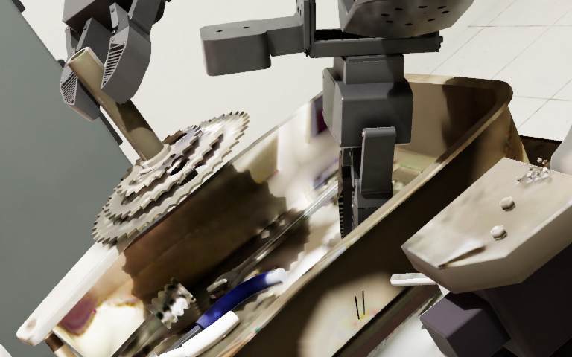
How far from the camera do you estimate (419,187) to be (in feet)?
2.590

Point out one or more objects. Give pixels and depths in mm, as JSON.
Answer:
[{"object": "chainring crankset", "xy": [162, 178], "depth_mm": 912}, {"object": "ribbed metal cylinder", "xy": [175, 300], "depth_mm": 976}, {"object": "silver wrench", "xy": [302, 218], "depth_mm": 1013}]

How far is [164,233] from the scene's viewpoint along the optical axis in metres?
1.020

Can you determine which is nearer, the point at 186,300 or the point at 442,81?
the point at 442,81

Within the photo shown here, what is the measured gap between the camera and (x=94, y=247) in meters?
0.933

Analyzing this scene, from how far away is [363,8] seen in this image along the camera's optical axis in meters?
0.687

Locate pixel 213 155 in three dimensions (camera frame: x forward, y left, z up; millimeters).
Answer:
(895, 60, 19)

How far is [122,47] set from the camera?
0.905 m

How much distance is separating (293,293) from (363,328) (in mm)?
83

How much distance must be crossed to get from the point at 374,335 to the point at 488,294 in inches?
7.17

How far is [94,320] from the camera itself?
100.1 centimetres

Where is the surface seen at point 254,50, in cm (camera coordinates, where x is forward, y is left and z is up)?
(77.9, 2.3, 9.1)

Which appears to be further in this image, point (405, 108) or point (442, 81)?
point (442, 81)

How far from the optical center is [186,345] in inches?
35.88

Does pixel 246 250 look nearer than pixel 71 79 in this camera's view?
No

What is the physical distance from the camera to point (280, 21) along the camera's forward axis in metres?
0.804

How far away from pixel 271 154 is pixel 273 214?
0.058 meters

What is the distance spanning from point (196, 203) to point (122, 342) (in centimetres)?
14.6
